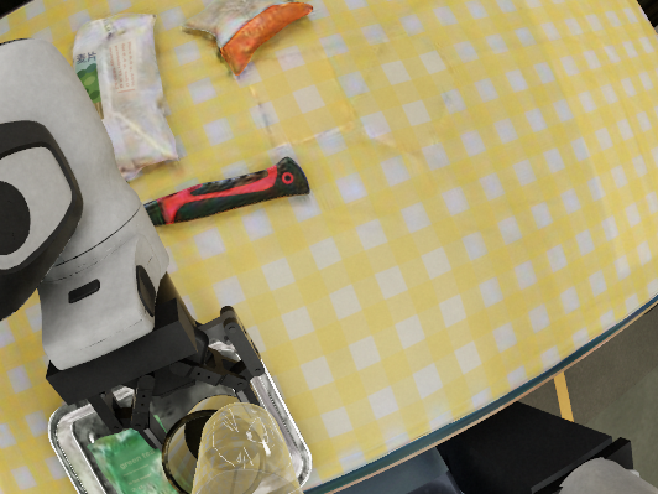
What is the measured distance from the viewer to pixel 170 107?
46.9 centimetres

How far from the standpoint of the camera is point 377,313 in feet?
1.557

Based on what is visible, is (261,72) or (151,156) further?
(261,72)

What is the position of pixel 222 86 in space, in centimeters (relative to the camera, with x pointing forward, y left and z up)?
(48.0, 11.5, 18.0)

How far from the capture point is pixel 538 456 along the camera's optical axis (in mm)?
547

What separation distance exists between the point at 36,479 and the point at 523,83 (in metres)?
0.762

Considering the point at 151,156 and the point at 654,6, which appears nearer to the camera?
the point at 151,156

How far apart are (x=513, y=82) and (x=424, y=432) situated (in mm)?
435

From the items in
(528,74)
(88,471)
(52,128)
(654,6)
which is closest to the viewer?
(52,128)

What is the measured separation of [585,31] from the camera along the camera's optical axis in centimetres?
57.1

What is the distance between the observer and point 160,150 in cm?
44.2

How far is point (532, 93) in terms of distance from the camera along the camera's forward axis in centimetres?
53.8

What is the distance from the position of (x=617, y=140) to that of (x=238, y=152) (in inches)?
20.20

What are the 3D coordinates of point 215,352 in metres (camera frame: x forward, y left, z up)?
(0.362, 0.092, -0.086)

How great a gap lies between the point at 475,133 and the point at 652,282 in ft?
1.090

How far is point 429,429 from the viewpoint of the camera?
469mm

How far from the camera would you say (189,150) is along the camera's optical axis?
1.531 feet

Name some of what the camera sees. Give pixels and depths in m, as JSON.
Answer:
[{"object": "metal tray", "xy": [76, 455], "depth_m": 0.401}]
